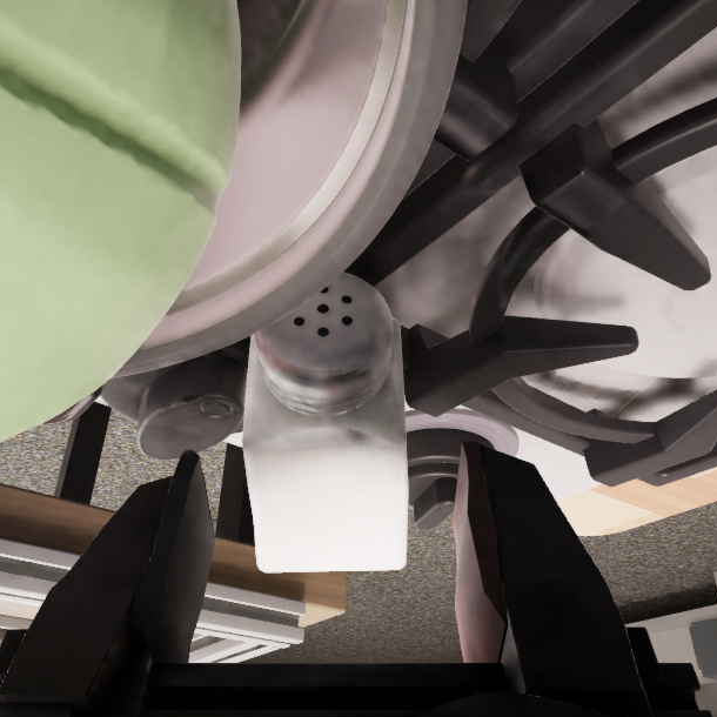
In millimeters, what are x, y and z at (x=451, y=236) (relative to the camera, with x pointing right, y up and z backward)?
(18, 23, -144)

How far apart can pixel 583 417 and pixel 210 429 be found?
0.292ft

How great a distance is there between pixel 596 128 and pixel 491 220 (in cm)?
3.1

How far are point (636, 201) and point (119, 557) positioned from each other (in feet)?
0.303

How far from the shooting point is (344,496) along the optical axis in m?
0.144

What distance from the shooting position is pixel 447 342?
15.7 cm

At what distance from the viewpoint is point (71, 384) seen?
0.173 feet

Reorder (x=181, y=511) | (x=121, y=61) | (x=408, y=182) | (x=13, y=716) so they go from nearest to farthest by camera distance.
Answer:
(x=121, y=61) → (x=408, y=182) → (x=13, y=716) → (x=181, y=511)

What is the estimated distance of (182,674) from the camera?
101 millimetres

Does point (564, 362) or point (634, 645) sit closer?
point (634, 645)

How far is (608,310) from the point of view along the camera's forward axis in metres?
0.154

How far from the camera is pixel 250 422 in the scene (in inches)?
5.18

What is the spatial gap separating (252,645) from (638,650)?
1.034 feet

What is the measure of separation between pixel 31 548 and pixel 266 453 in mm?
230

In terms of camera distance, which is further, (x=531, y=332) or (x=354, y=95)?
(x=531, y=332)

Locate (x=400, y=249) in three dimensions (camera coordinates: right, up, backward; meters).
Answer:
(0.007, 0.019, -0.131)

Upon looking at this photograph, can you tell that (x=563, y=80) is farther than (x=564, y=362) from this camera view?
No

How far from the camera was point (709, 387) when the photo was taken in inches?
7.59

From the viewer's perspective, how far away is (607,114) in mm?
119

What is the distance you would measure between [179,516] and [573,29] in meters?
0.088

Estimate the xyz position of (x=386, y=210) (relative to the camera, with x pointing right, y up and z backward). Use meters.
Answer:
(0.002, 0.013, -0.065)

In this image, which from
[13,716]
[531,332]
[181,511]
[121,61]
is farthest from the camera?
[531,332]

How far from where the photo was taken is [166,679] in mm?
100
